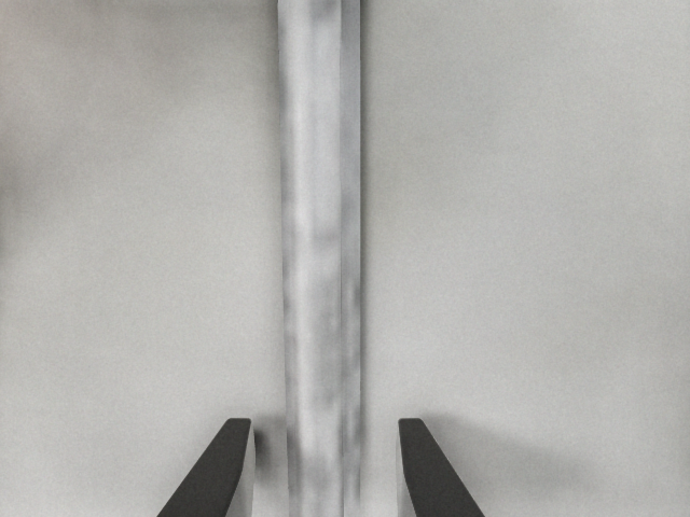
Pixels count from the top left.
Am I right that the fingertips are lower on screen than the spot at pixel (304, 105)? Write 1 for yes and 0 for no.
1
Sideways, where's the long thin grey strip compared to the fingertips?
0.3 cm to the left
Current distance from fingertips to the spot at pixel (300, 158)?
roughly 4.9 cm
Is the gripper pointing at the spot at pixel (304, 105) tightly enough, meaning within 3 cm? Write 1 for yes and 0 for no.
0
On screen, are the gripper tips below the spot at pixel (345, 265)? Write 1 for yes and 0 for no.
1
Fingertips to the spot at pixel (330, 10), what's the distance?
roughly 7.1 cm
